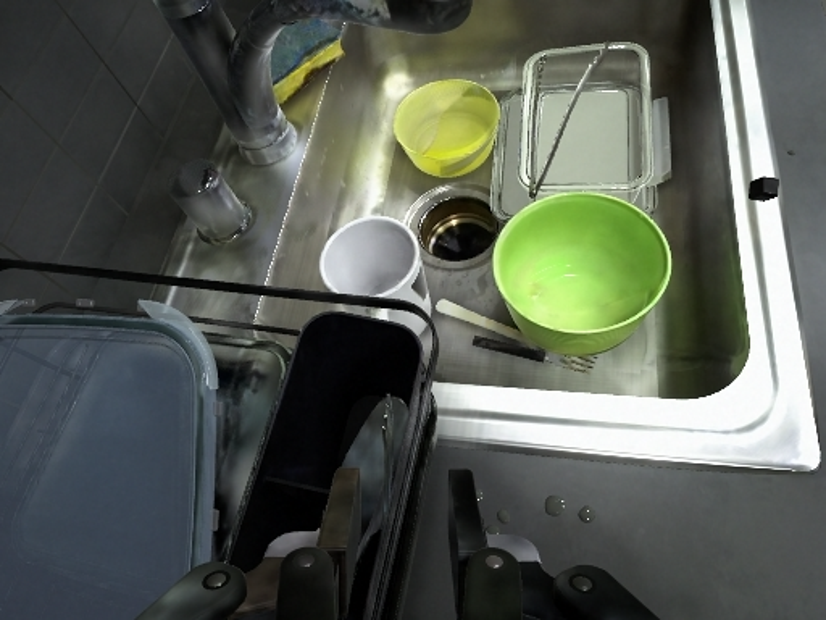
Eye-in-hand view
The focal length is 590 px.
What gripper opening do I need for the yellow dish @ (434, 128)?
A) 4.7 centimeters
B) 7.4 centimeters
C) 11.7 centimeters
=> C
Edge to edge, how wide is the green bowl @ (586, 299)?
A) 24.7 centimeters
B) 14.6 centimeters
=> B
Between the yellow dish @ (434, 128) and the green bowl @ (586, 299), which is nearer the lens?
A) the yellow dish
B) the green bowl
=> B
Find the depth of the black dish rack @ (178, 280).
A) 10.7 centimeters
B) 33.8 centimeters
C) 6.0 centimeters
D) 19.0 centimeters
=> B
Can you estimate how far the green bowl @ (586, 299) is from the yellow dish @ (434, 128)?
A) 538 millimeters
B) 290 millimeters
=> B
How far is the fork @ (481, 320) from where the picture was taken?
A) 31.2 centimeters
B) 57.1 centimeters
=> B
